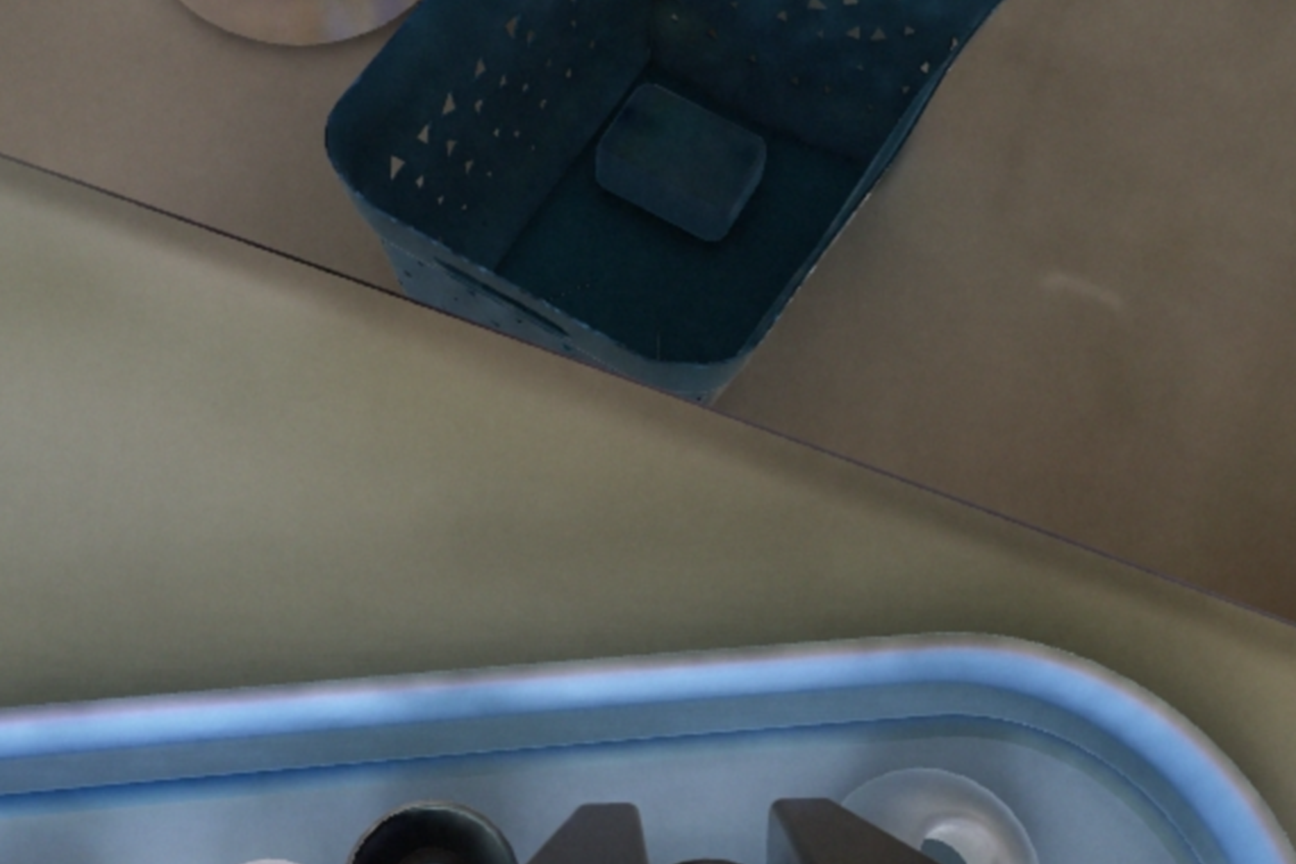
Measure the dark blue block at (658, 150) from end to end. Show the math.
Actual size ≈ 10.4 cm
Edge pixels: (609, 126), (750, 197)
Size in the image = sqrt((750 - 609)^2 + (197 - 126)^2) = 158 px
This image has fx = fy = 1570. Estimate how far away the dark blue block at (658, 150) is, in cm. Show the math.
Depth = focal length * actual size / size in the image = 1570 * 10.4 / 158 = 103.3 cm
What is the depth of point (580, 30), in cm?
100.1
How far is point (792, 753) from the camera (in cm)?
13.5
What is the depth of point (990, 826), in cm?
12.4
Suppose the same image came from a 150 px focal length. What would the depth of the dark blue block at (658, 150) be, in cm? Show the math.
Depth = focal length * actual size / size in the image = 150 * 10.4 / 158 = 9.9 cm
